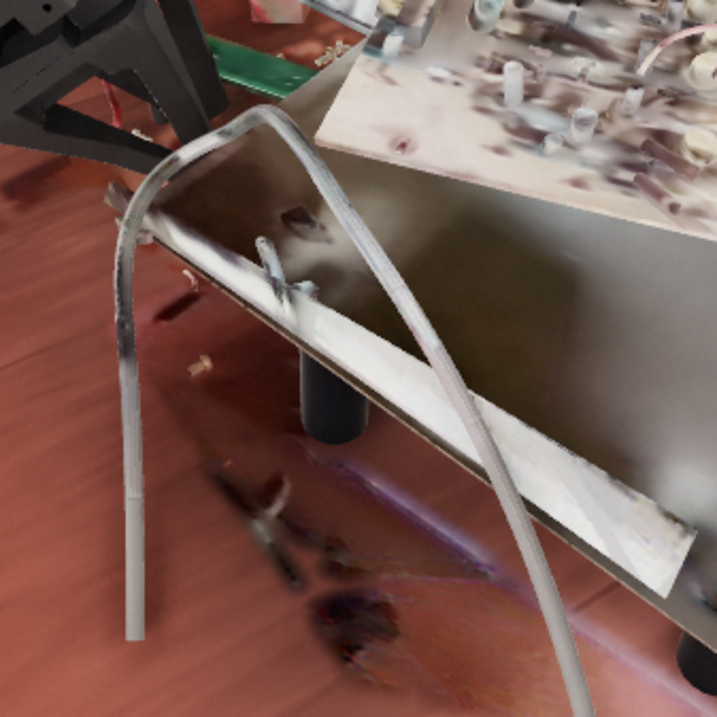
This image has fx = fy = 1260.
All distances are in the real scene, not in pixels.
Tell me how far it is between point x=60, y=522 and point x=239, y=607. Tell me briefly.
Roughly 58 millimeters.

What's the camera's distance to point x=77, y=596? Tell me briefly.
Roughly 335 millimeters from the viewpoint.

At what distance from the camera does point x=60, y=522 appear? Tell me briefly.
350 millimeters, roughly.

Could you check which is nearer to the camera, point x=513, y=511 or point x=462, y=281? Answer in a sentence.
I'd say point x=513, y=511.

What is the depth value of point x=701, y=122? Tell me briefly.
312 millimeters from the camera.

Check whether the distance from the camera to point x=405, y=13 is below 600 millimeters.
yep

